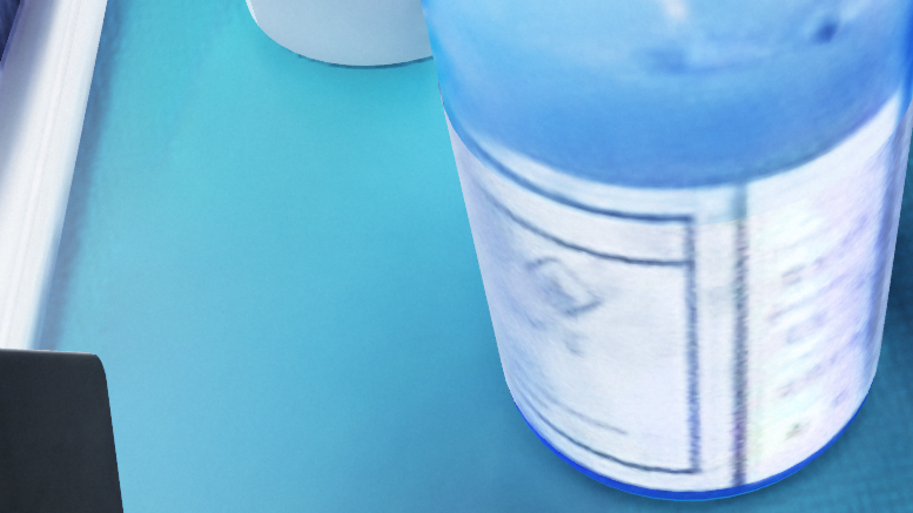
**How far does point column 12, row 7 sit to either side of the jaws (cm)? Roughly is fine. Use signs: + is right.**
-12

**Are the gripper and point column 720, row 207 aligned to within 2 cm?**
yes

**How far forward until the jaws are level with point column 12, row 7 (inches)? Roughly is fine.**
7

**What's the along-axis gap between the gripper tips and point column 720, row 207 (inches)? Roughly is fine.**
2

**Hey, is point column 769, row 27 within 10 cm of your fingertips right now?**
yes

